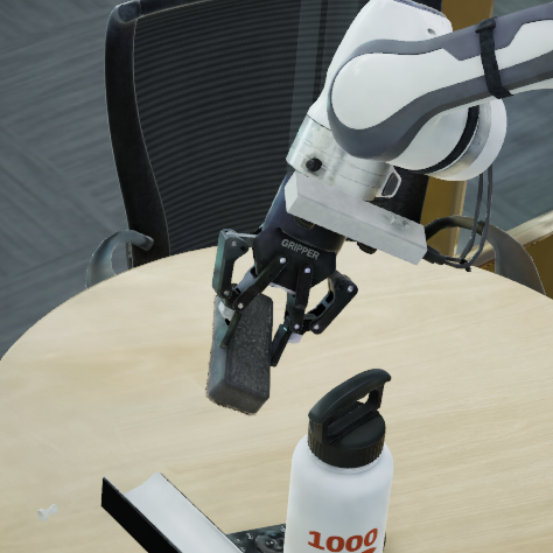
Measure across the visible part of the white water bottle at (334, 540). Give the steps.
Physical span ~ 9.0 cm
Endpoints: (284, 535), (383, 545)
Span in the image = sqrt((383 - 284)**2 + (545 - 535)**2) = 100 px
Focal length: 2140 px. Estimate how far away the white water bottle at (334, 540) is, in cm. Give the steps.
Distance from the camera = focal length * physical span / span in the image = 2140 * 9.0 / 100 = 192.6 cm
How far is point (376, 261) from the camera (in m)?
2.464
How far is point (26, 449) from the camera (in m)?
2.163
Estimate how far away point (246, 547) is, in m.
2.050
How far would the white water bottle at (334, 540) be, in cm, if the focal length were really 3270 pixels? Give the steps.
Distance from the camera = focal length * physical span / span in the image = 3270 * 9.0 / 100 = 294.3 cm
